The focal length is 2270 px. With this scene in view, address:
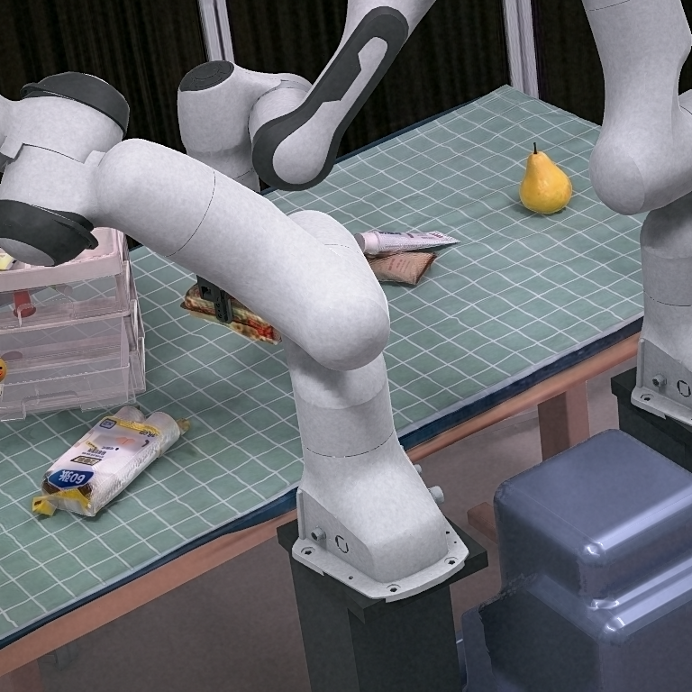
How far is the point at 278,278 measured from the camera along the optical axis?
2453 mm

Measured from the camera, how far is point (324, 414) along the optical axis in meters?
2.579

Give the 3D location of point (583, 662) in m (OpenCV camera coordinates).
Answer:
(0.279, 0.372, 2.665)

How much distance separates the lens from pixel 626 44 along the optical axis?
2.665 meters

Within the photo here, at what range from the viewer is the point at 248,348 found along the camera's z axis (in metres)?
3.138

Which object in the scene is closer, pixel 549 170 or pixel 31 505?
pixel 31 505

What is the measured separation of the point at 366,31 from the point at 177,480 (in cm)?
62.6

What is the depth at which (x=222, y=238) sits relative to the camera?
2.429 meters

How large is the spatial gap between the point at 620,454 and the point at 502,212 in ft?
2.349

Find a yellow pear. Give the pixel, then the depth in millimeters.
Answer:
(541, 186), 3340 millimeters

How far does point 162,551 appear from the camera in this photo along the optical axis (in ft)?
9.037

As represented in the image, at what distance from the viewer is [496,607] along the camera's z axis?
2.799 m

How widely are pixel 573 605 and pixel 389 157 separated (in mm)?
1127

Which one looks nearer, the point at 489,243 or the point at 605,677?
the point at 605,677

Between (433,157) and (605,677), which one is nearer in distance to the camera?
(605,677)

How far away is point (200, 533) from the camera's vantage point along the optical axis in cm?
277.4

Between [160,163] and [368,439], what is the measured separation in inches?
16.65

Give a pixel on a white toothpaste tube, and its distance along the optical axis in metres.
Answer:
[423, 240], 3.284 metres

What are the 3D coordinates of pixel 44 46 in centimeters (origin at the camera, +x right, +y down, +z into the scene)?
(-44.6, -44.4, 335.9)
